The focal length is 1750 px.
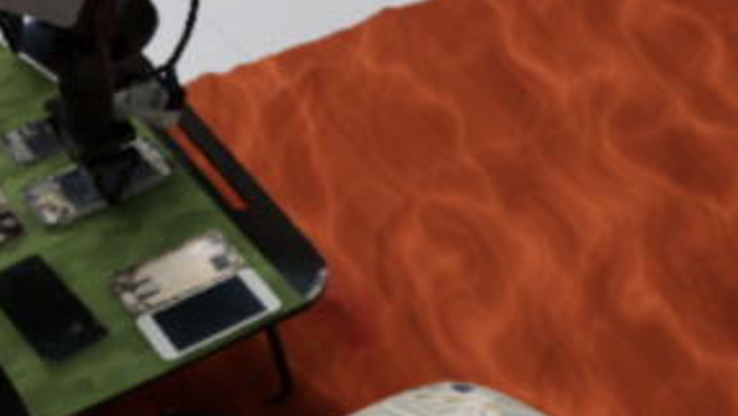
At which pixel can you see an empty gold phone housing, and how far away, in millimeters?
(199, 267), 1859 millimeters

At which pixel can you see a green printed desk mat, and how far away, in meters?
[70, 391], 1.740 meters

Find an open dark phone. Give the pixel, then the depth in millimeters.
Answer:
(52,210), 1915 millimeters

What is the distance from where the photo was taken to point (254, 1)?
271.6 cm

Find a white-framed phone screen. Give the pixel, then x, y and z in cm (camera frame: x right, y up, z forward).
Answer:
(163, 324), at (-21.1, -11.9, 179.8)

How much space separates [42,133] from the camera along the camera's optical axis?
2.013m

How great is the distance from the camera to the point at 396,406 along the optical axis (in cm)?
182.3

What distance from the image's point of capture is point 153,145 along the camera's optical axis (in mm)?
1996

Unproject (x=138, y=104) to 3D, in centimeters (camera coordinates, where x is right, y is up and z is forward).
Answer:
(-25.3, 11.3, 190.7)

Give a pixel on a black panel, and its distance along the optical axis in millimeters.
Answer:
(42, 326), 1797 millimeters

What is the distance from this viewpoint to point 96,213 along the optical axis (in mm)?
1923

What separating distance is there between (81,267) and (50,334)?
10.2 cm

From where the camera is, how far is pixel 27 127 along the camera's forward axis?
2017 millimetres

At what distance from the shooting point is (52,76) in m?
2.087

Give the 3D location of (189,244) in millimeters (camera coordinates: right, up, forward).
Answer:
(-193, -39, 1884)

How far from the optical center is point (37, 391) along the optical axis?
5.708ft
